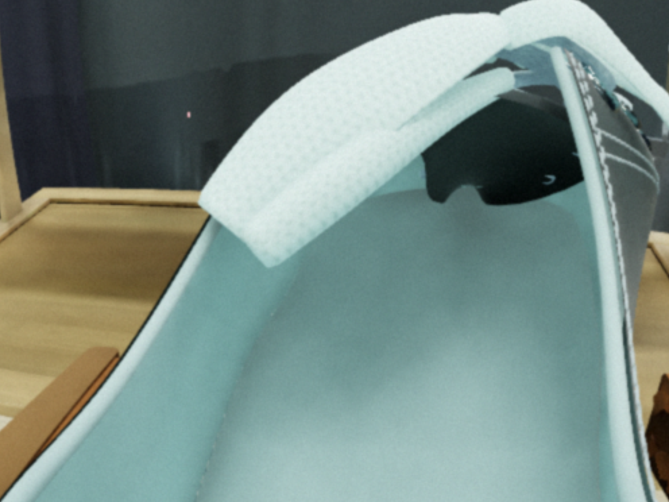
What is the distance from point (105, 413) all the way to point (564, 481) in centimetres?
6.8

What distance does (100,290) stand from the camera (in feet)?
0.966

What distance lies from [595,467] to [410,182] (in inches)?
3.59

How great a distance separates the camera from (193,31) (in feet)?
6.004

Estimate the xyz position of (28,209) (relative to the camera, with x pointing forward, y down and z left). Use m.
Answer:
(0.386, -0.033, 0.214)

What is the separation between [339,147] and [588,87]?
0.037 m

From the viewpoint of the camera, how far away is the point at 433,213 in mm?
174

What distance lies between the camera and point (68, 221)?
37.4 cm

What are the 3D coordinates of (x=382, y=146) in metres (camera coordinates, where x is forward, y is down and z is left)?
(0.064, -0.011, -0.005)

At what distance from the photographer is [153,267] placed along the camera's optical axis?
1.036 feet

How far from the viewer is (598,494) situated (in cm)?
7.9

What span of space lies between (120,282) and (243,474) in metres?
0.235

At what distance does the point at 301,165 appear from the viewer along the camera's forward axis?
0.064 m

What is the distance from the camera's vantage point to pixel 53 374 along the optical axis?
0.765 ft

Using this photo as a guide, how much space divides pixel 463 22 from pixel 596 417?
6.9 centimetres

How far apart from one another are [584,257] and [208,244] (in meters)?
0.111

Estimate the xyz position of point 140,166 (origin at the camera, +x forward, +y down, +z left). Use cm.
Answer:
(187.4, -27.9, 62.4)

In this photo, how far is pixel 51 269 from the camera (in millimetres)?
316
